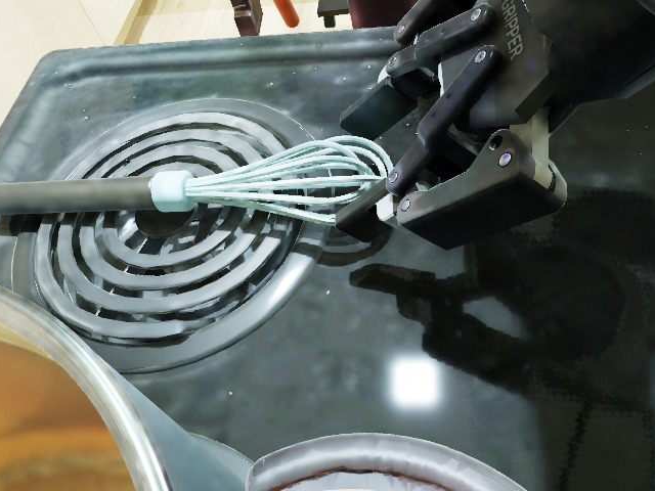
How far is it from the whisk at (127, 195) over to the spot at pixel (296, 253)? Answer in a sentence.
distance from the whisk at (127, 195) to the spot at pixel (296, 253) is roughly 0.094 m

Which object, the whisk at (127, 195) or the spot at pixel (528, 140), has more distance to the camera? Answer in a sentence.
Between the whisk at (127, 195) and the spot at pixel (528, 140), the object deeper in the scene is the whisk at (127, 195).

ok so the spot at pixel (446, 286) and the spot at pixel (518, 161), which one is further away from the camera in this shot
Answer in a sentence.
Of the pair the spot at pixel (446, 286) and the spot at pixel (518, 161), the one farther out is the spot at pixel (446, 286).

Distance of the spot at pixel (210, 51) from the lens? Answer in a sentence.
The distance from the camera to the spot at pixel (210, 51) comes out to 0.418 m.

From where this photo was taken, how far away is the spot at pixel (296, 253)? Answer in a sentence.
In this image, the depth of the spot at pixel (296, 253) is roughly 0.316 m.

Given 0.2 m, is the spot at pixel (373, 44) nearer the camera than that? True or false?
false

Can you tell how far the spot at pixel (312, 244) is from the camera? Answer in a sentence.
The photo places the spot at pixel (312, 244) at a depth of 0.318 m.

